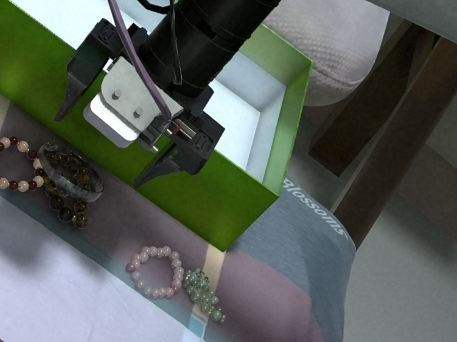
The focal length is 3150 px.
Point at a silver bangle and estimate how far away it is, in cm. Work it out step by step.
Position in the image: (78, 192)
Edges: (41, 147), (98, 196)
Apparent span = √((98 − 41)² + (196 − 147)²) = 75 px
Actual span ≈ 5.8 cm
Depth = focal length × actual span ÷ apparent span = 3150 × 5.8 ÷ 75 = 243.6 cm
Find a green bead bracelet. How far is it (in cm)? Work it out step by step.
Position in the image: (204, 307)
Edges: (188, 270), (222, 323)
Apparent span = √((222 − 188)² + (323 − 270)²) = 63 px
Actual span ≈ 5.0 cm
Depth = focal length × actual span ÷ apparent span = 3150 × 5.0 ÷ 63 = 250.0 cm
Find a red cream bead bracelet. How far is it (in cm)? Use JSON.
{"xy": [36, 182], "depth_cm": 239.3}
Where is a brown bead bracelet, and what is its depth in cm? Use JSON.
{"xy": [50, 189], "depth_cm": 239.8}
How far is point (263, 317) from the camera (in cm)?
247.0
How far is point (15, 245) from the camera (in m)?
2.340
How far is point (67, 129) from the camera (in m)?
2.461
